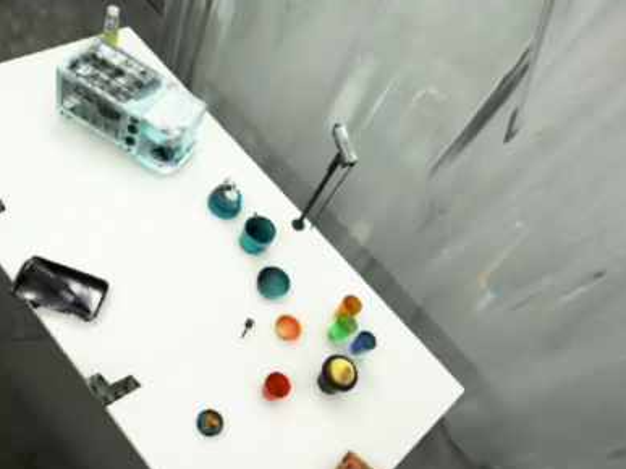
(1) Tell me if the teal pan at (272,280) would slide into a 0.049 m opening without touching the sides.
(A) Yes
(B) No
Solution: (B)
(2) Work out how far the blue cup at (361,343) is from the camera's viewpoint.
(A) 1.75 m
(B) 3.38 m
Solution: (A)
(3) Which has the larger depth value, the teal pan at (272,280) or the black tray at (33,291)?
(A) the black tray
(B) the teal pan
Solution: (B)
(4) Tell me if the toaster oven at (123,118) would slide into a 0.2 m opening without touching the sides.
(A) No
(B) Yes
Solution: (A)
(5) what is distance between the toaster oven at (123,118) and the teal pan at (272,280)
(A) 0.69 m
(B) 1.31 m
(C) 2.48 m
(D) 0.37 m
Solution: (A)
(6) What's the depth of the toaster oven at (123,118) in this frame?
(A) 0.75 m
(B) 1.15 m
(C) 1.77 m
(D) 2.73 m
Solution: (C)
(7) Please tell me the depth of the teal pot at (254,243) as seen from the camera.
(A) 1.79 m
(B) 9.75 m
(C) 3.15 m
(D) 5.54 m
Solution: (A)
